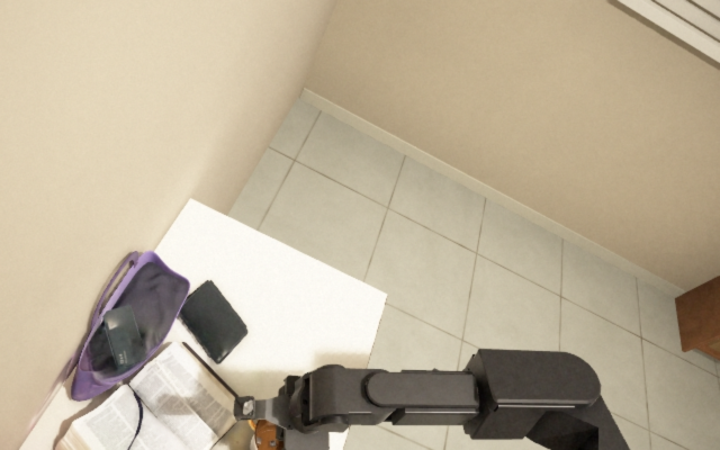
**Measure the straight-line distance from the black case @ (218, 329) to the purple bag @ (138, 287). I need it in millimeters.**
Roughly 158mm.

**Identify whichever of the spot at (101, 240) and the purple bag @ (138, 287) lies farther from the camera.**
The purple bag @ (138, 287).

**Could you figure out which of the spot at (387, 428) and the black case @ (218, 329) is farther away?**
The spot at (387, 428).

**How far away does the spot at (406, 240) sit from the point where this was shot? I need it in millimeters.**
Roughly 2272mm.

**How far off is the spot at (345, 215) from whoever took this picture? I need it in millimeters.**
Roughly 2215mm.

